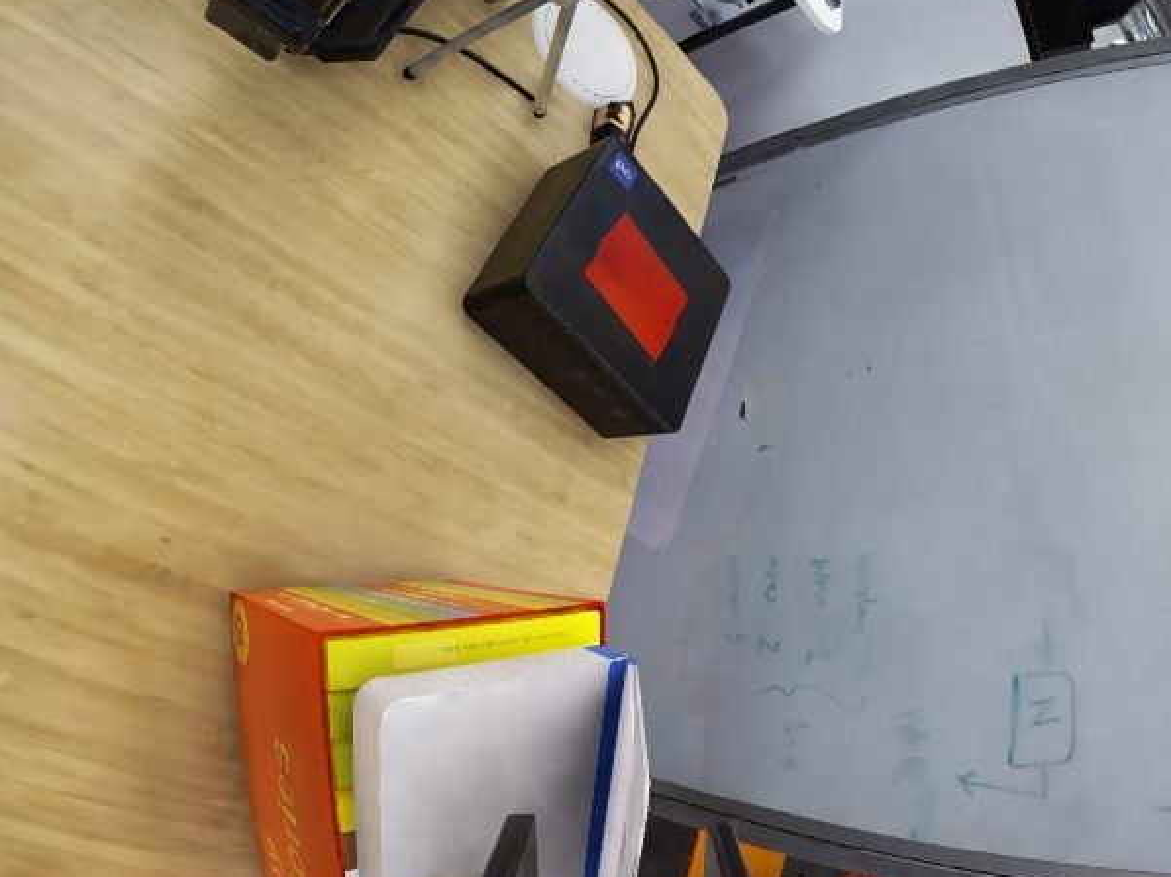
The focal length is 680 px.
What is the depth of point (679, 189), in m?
0.427
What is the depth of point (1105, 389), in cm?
60.5
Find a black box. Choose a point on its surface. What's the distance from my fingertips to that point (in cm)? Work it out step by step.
Where the fingertips would meet: pixel (622, 854), depth ≈ 14.9 cm
Black box: pixel (618, 307), depth ≈ 30.6 cm
Forward = object depth − fingertip depth = 30.6 − 14.9 = 15.7 cm
Right of the fingertips ≈ -0.2 cm
Down from the fingertips ≈ -17.5 cm
Straight-line distance = √(forward² + right² + down²) = √(15.7² + (-0.2)² + (-17.5)²) = 23.5 cm
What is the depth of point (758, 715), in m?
0.814
